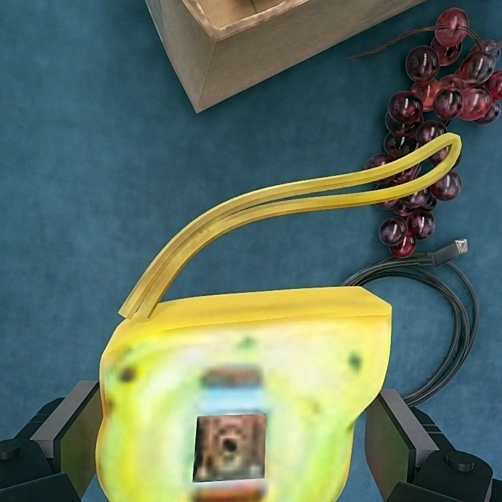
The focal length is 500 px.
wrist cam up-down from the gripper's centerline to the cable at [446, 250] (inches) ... up 0.9
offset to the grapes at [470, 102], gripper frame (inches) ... right 5.3, then up 4.6, then forward 6.5
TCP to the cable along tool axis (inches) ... 8.0
